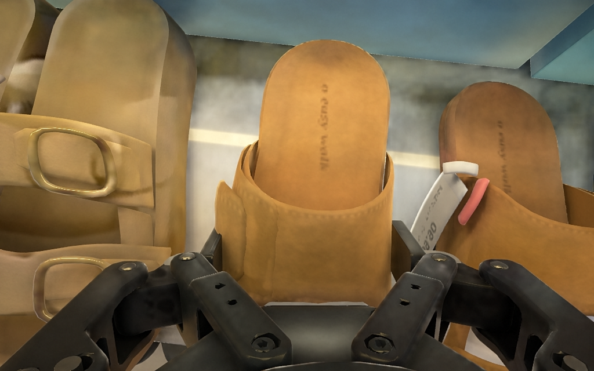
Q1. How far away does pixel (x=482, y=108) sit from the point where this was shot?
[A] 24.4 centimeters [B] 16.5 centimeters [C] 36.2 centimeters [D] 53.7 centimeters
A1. A

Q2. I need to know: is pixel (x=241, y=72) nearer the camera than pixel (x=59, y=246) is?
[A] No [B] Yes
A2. A

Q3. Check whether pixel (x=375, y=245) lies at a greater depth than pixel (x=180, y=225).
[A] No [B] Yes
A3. A

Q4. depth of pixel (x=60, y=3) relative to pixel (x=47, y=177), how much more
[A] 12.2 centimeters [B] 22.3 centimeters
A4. A

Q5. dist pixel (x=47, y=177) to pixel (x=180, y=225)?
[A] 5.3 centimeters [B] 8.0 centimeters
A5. B

